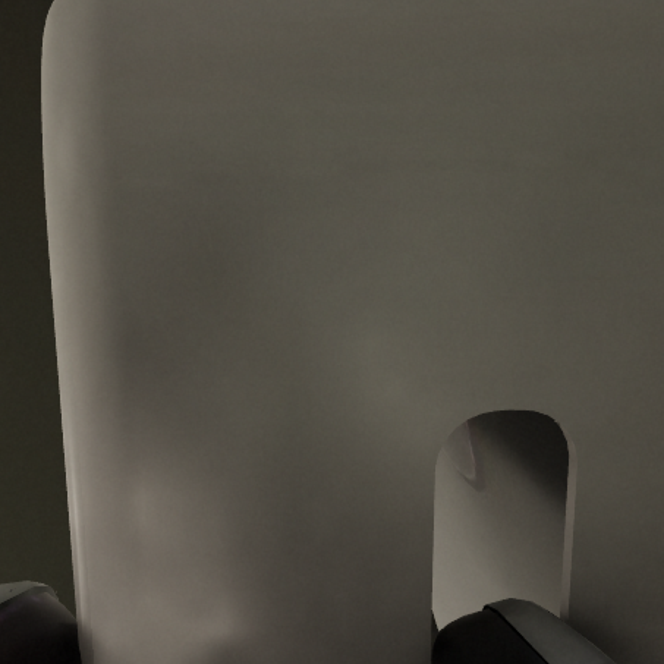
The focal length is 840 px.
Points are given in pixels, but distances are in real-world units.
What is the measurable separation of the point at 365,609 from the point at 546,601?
29.0 cm

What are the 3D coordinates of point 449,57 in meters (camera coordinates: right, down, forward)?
(0.015, -0.035, 0.108)

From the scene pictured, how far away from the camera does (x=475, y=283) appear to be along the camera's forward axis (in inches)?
4.26

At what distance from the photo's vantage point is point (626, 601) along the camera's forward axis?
122mm

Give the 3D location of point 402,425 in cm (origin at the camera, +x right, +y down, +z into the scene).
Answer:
(0.9, 1.2, 11.1)

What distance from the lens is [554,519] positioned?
31.2 cm

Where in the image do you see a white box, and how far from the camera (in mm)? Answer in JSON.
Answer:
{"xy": [244, 606], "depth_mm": 113}

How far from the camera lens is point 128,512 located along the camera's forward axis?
0.107 metres

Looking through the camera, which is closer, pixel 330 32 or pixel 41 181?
pixel 330 32

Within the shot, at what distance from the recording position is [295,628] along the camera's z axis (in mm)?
115

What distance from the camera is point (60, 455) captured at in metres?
1.313

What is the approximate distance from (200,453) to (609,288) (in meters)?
0.057

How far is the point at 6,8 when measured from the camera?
926 mm

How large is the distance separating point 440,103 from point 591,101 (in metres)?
0.020

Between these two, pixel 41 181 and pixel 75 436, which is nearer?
pixel 75 436

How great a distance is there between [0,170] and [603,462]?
1.037m

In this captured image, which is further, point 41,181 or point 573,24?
point 41,181

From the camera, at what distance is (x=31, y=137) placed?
1017 mm
